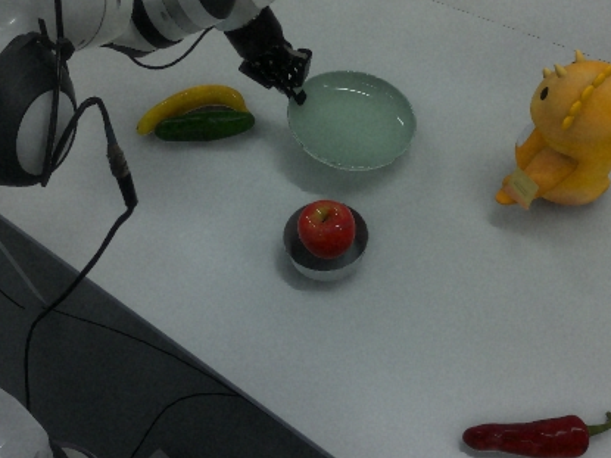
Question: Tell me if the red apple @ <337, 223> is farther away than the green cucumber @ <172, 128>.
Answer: nope

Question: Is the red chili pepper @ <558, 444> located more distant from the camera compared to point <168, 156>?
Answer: nope

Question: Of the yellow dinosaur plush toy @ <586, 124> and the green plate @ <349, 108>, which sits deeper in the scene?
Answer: the green plate

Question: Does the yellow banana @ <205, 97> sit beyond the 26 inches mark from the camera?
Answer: yep

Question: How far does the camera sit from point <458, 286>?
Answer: 38.7 inches

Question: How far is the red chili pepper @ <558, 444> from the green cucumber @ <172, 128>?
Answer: 28.3 inches

